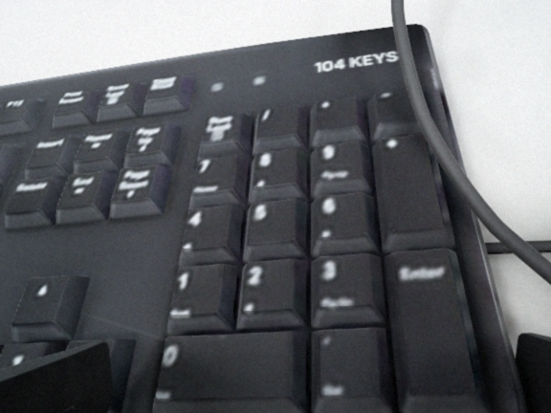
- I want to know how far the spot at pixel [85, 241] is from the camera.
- I'd say 138 mm.
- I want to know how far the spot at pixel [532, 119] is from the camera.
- I'd say 147 mm.
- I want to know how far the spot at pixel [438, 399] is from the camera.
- I'd say 87 mm.
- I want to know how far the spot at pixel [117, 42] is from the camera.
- I'd say 239 mm.
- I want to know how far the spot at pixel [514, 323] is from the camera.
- I'd say 111 mm.
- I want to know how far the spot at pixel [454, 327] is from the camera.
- I'd say 93 mm.
